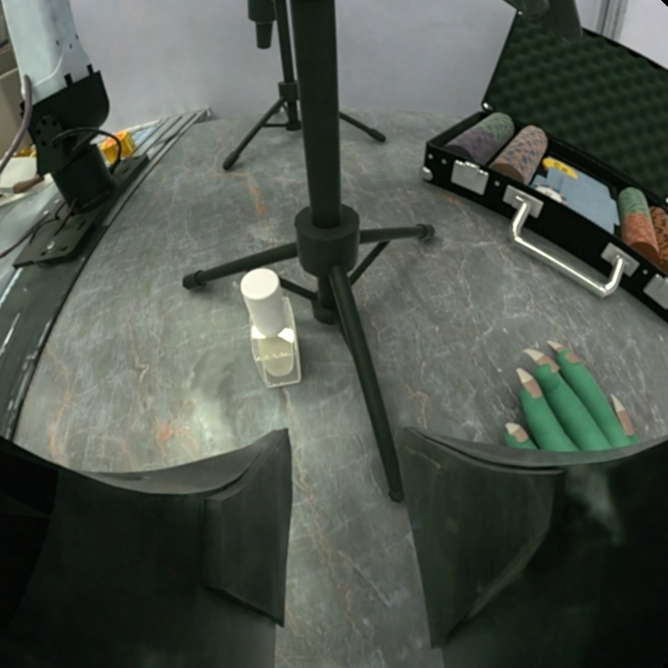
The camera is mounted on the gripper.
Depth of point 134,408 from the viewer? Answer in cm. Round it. About 16cm.
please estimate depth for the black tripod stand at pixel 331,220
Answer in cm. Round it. About 12cm.
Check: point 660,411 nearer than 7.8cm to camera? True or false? False.
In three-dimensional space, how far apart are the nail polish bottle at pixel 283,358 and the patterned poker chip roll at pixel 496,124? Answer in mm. About 355mm.
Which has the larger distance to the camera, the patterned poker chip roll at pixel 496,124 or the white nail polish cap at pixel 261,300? The patterned poker chip roll.
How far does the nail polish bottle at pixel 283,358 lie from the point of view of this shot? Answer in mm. About 145mm.
